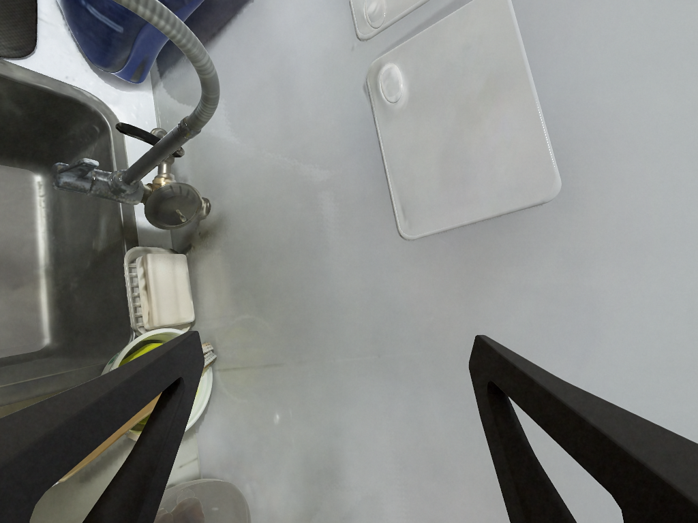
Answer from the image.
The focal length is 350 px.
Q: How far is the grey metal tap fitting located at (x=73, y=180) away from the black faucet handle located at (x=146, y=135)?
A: 9.3cm
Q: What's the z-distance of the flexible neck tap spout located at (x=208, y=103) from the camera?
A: 28.0cm
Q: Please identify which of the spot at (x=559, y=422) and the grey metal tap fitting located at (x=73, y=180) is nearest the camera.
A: The spot at (x=559, y=422)
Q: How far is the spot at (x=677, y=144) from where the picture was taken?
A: 22.3cm
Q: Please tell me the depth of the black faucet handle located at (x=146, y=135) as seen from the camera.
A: 40.2cm
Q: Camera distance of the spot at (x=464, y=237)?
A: 29.5cm
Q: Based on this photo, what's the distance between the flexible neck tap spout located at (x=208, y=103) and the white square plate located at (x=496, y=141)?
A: 23.3cm
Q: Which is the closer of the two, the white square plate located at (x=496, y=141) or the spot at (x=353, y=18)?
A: The white square plate located at (x=496, y=141)
